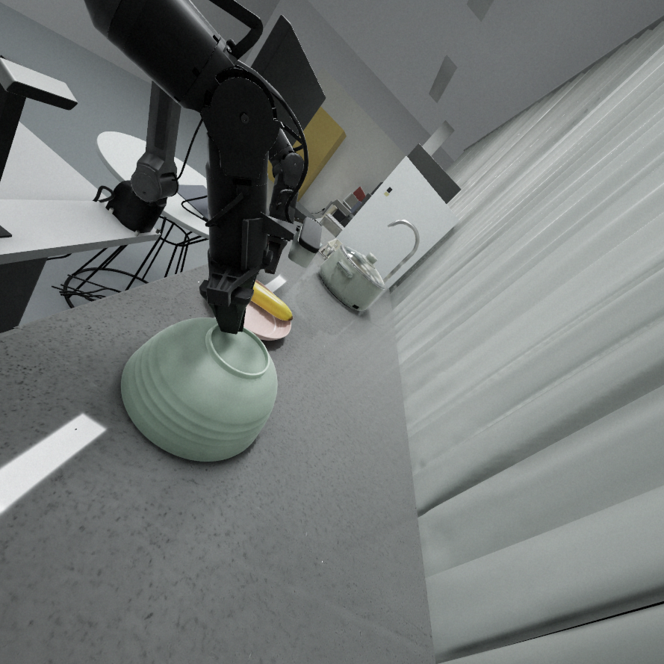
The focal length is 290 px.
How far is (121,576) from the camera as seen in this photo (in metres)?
0.231

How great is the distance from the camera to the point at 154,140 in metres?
0.591

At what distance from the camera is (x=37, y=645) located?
0.611ft

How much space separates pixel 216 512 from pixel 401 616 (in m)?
0.281

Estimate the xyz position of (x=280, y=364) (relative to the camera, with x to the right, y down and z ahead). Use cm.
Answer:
(-10.0, 6.1, 55.7)

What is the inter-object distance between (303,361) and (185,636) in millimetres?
428

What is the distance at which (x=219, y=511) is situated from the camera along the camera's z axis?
1.024ft

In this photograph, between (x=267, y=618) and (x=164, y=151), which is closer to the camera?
(x=267, y=618)

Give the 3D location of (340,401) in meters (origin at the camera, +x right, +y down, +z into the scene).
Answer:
(0.014, 0.144, 0.618)

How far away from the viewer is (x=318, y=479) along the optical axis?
17.19 inches

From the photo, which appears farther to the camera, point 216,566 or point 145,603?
point 216,566

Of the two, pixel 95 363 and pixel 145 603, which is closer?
pixel 145 603

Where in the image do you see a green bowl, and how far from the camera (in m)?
[198,389], 0.302 m

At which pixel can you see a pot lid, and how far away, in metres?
[358, 258], 1.039 metres

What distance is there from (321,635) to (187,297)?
1.567ft

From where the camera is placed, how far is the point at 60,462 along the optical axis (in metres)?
0.248

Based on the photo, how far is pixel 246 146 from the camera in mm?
235

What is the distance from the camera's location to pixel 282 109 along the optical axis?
0.980 meters

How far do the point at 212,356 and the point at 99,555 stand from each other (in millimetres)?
179

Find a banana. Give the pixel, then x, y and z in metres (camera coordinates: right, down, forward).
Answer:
(273, 307), at (-0.125, -0.053, 0.615)
